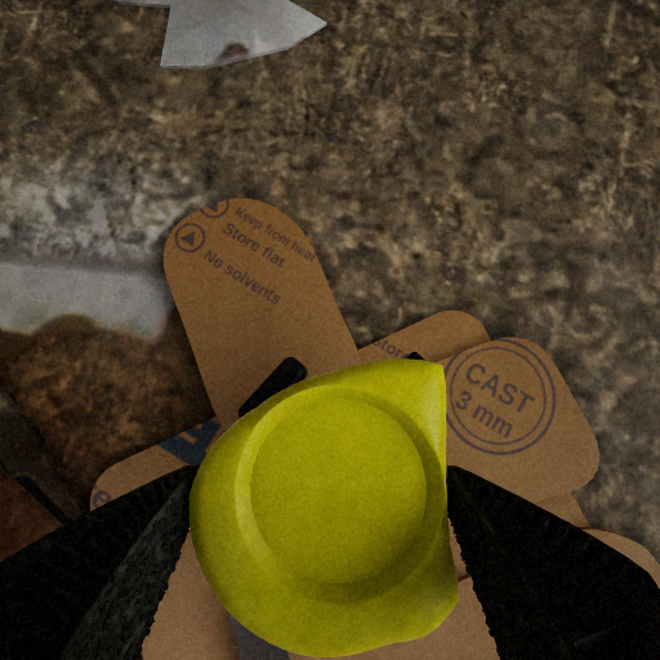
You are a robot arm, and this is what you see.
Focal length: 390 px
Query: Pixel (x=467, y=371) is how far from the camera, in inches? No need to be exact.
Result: 7 in, roughly.
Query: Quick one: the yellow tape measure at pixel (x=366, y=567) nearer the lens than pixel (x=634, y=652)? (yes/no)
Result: No.
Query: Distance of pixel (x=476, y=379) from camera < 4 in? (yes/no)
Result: No.
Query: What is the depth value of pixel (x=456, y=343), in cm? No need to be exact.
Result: 19 cm or so.
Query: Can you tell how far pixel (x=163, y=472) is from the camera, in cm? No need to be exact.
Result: 18 cm.
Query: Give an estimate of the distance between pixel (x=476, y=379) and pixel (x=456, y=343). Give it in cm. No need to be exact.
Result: Around 2 cm, point to point.
